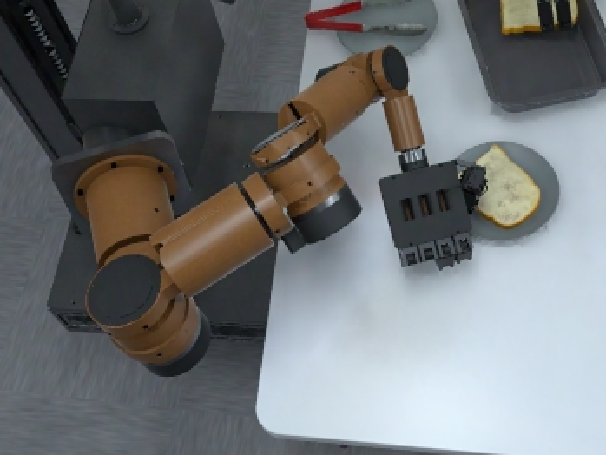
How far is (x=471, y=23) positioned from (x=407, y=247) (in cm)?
53.2

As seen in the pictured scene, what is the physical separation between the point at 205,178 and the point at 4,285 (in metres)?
0.767

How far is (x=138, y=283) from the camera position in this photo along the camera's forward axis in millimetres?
1388

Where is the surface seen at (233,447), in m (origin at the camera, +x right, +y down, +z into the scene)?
(-0.167, 0.527, 2.337)

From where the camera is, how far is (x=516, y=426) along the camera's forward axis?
1.514m

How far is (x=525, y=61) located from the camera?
6.056 feet

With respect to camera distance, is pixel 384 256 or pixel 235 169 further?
pixel 235 169

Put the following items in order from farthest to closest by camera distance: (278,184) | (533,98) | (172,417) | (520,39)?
(172,417) > (520,39) > (533,98) > (278,184)

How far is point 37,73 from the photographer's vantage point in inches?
67.11

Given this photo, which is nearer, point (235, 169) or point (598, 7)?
point (598, 7)

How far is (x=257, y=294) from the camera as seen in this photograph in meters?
2.074

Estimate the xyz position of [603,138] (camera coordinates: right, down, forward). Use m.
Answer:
(0.540, -0.161, 1.743)

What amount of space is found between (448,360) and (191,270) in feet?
1.572

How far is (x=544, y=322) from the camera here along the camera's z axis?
159.0cm

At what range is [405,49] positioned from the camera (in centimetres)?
189.3

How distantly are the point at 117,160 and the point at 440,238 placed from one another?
529mm

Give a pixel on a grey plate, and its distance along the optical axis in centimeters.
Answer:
(546, 174), 171.0 centimeters

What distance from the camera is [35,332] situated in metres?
2.568
